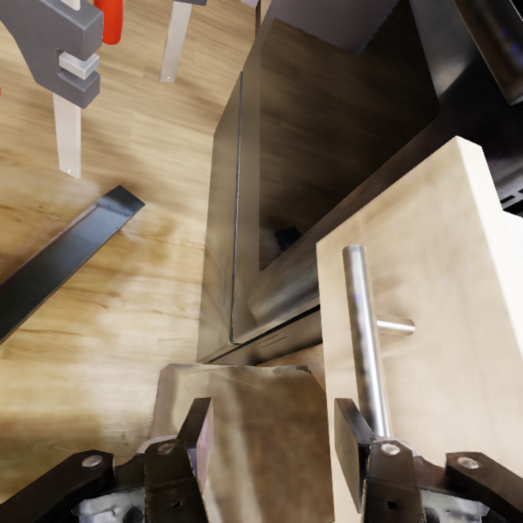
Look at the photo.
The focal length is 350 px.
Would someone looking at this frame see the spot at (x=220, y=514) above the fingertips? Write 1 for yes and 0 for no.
0.
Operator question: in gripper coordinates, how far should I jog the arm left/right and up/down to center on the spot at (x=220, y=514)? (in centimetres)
4.5 centimeters to the left, 18.4 centimeters down.
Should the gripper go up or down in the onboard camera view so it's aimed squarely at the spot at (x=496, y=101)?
Up.
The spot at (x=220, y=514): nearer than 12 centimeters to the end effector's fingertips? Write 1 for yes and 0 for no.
0
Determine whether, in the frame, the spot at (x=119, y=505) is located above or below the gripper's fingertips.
Below.
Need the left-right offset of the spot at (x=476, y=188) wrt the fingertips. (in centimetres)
9.0 centimeters to the right.
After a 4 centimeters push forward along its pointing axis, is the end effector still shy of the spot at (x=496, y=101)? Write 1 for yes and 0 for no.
1
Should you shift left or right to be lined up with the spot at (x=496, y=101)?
Right.
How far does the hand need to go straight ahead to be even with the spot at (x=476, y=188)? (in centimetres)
Around 1.1 centimeters.
